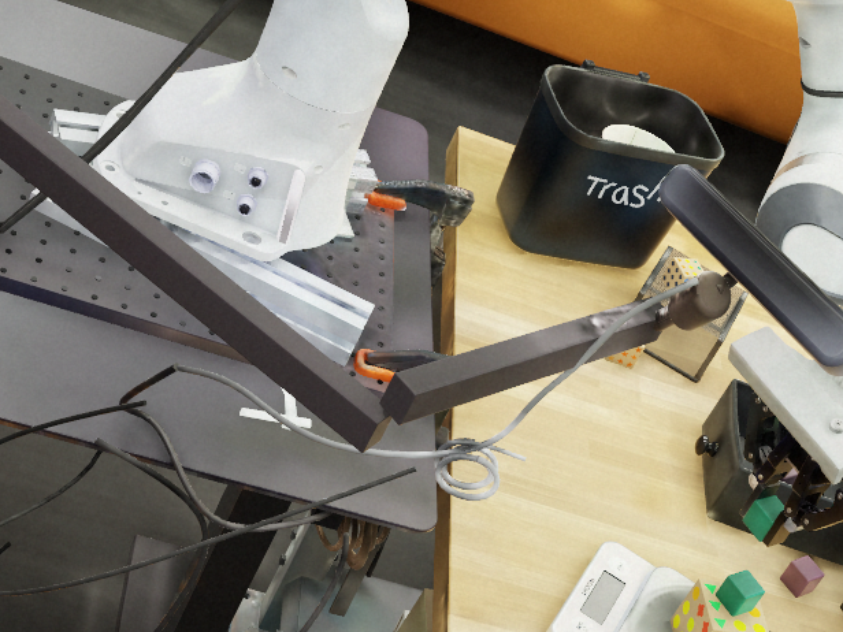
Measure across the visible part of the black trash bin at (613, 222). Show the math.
True size ≈ 21.1 cm
Edge pixels: (576, 261), (648, 75)
Size in pixels = √((648 - 576)² + (261 - 75)²) = 199 px
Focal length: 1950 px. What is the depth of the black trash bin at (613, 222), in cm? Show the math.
Depth = focal length × true size / size in pixels = 1950 × 21.1 / 199 = 206.8 cm
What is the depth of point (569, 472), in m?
1.792
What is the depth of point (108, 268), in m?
1.641
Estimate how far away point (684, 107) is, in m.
2.080
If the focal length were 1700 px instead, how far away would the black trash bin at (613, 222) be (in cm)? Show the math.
Depth = focal length × true size / size in pixels = 1700 × 21.1 / 199 = 180.3 cm
